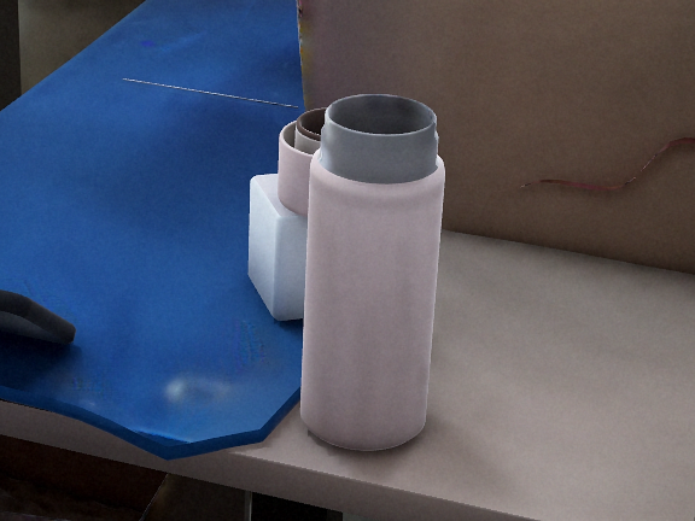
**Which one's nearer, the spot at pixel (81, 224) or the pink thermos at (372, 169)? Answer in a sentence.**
The nearer one is the pink thermos at (372, 169).

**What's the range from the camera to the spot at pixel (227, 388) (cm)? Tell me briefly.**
84.6 cm.

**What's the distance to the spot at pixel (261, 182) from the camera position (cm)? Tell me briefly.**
Around 91.8 cm.

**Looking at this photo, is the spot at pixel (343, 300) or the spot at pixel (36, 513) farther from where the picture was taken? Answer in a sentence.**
The spot at pixel (36, 513) is more distant.

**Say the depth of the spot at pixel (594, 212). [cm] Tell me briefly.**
About 100.3 cm from the camera.

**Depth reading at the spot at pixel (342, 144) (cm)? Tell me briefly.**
Maybe 75.2 cm.

